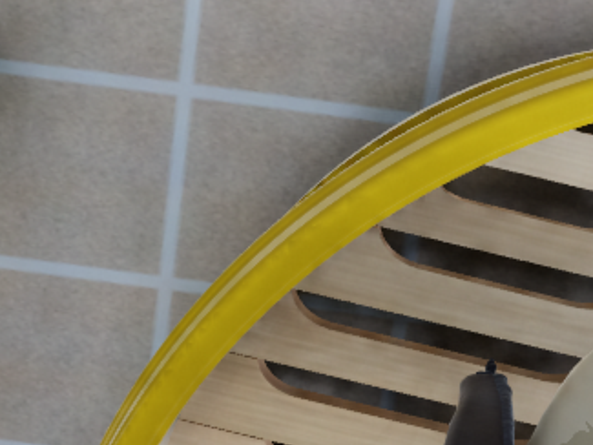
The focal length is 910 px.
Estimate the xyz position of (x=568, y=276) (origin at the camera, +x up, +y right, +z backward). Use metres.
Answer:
(-0.011, 0.054, -0.176)

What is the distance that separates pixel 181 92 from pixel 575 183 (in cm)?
7.7

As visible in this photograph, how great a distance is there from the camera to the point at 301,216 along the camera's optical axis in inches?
4.61

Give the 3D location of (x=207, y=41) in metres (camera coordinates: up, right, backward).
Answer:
(0.035, -0.017, -0.175)

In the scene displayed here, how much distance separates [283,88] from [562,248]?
0.203 feet

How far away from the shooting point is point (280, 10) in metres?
0.17

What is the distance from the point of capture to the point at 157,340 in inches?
7.32

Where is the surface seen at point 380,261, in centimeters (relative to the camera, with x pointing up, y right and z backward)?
(-0.7, 1.4, -15.1)

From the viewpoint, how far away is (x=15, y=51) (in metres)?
0.18

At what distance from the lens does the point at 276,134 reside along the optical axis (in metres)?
0.18

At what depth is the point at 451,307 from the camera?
5.94 inches

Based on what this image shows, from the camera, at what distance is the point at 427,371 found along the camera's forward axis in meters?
0.15

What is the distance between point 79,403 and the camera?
190mm

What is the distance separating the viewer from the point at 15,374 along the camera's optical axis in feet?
0.62
